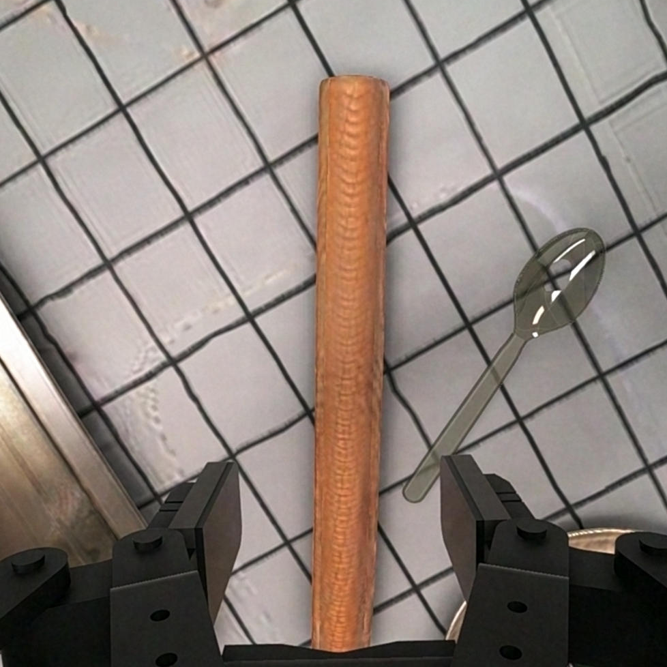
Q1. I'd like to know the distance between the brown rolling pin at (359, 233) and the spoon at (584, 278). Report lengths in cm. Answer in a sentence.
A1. The direct distance between the brown rolling pin at (359, 233) and the spoon at (584, 278) works out to 10 centimeters.

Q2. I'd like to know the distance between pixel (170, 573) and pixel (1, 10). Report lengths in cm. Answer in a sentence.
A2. The direct distance between pixel (170, 573) and pixel (1, 10) works out to 23 centimeters.

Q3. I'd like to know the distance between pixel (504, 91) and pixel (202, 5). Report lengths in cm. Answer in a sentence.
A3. The direct distance between pixel (504, 91) and pixel (202, 5) works out to 12 centimeters.

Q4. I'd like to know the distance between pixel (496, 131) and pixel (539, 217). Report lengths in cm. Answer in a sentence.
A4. The direct distance between pixel (496, 131) and pixel (539, 217) works out to 4 centimeters.

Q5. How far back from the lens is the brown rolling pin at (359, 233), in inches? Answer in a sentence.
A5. The range from the camera to the brown rolling pin at (359, 233) is 9 inches.

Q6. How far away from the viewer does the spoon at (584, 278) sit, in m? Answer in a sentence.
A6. The spoon at (584, 278) lies at roughly 0.25 meters from the camera.

